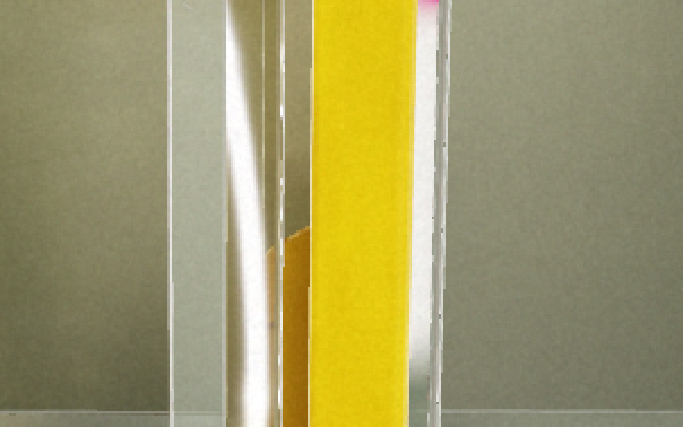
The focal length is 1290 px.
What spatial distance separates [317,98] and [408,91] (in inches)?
0.40

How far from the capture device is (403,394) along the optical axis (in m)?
0.153

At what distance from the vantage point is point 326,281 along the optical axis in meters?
0.149

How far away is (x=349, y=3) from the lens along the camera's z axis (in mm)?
142

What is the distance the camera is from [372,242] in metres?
0.148

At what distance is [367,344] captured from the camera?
0.494 feet

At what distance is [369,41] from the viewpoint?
0.143 meters

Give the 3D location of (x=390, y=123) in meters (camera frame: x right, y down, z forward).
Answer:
(0.005, -0.010, 0.145)

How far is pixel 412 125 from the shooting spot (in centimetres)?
14.6

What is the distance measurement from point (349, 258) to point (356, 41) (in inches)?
0.98

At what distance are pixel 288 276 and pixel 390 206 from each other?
1.6 cm

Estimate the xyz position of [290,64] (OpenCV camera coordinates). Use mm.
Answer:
(-11, -33, 288)

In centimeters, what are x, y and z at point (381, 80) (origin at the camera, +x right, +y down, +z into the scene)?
(0.4, -1.5, 14.4)

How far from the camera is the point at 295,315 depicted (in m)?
0.156

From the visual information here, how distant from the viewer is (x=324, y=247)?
0.148 meters
